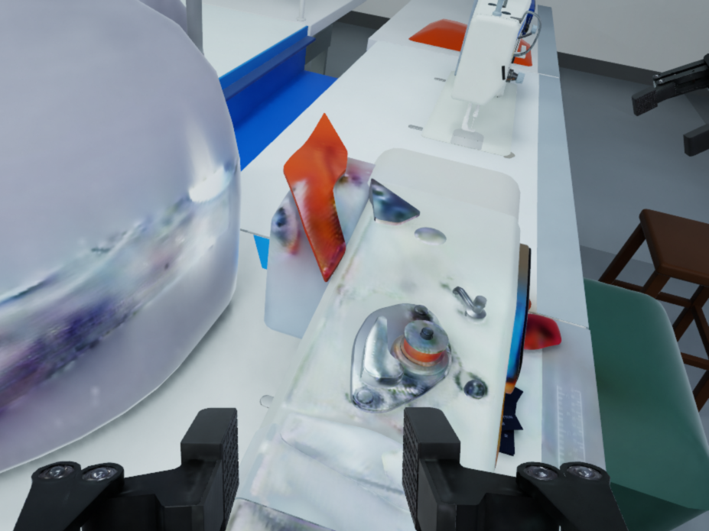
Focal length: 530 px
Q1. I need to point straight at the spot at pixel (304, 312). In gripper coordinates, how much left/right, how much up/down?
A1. 1.0 cm to the left, 2.4 cm down

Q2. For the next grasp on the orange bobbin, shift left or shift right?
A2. right

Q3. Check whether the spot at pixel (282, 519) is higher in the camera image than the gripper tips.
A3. no

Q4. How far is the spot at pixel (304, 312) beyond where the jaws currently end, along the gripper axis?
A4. ~28.2 cm

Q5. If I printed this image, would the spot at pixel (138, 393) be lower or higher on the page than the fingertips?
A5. higher

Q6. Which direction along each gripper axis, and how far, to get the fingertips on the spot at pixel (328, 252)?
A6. 0.6 cm to the right, 2.5 cm up, 22.6 cm forward

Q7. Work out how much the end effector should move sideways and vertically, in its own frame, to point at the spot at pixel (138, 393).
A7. 15.4 cm to the left, 10.4 cm down

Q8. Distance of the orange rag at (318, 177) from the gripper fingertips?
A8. ~28.9 cm

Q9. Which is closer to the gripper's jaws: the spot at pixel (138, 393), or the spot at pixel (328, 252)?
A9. the spot at pixel (328, 252)

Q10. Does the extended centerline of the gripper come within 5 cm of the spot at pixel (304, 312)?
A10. yes

